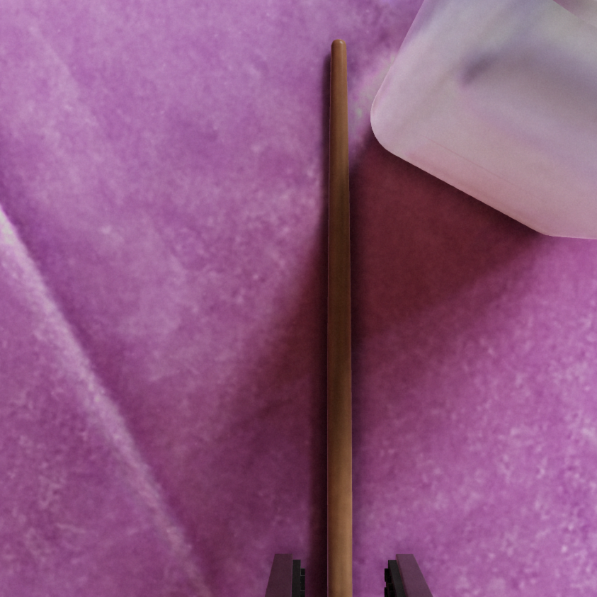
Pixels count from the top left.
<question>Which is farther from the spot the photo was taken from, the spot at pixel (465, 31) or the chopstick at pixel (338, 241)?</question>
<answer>the chopstick at pixel (338, 241)</answer>
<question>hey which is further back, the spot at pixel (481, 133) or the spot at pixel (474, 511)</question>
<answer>the spot at pixel (474, 511)</answer>
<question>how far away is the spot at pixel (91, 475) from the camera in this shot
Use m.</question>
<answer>0.222 metres</answer>
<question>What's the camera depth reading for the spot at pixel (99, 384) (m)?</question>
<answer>0.219 metres</answer>
